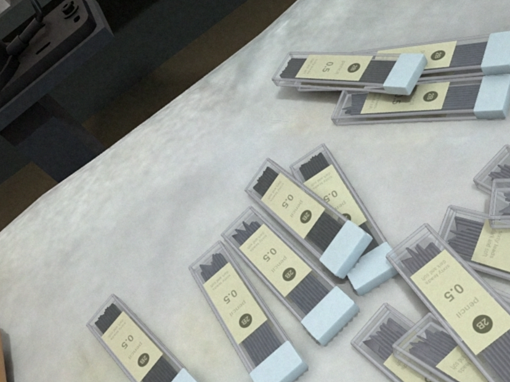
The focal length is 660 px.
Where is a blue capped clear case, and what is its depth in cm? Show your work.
Position in the image: (281, 261)
Edges: (271, 290), (305, 256)
Apparent span = √((305 − 271)² + (290 − 256)²) = 48 px
True span ≈ 1.8 cm
Depth = focal length × true span ÷ apparent span = 660 × 1.8 ÷ 48 = 24.8 cm
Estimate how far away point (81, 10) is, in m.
0.519
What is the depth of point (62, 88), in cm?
143.2
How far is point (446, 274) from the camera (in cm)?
20.2
